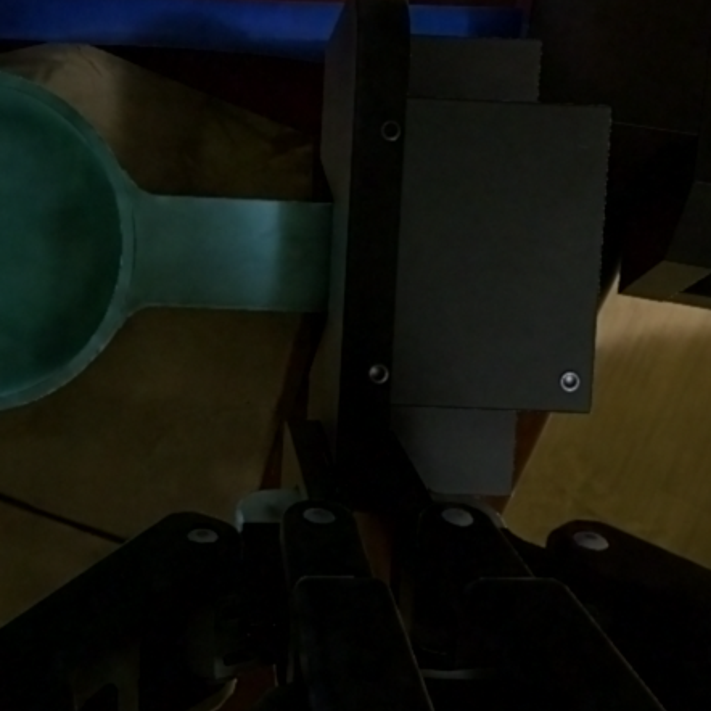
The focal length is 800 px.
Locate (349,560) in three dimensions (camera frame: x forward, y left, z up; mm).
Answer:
(112, 2, -28)

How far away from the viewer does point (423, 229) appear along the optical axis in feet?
0.475

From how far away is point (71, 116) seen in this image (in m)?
0.154

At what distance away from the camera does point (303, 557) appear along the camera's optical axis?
0.364 feet

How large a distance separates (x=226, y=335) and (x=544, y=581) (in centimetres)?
12.7

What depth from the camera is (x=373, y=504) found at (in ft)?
0.497

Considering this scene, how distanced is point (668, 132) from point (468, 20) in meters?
0.058

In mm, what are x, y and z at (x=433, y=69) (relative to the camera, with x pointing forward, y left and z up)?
(178, -15, 62)

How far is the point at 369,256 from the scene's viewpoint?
0.471 feet

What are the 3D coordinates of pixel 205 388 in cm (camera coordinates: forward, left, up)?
(21.1, 4.1, -0.9)

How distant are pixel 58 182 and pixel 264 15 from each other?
75mm

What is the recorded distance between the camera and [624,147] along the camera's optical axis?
20.2 centimetres

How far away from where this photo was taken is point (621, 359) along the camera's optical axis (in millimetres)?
395

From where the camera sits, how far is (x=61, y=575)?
19.8 centimetres

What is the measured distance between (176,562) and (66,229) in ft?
0.352

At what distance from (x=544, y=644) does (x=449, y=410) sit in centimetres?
9.0

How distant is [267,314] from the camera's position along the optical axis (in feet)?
0.712
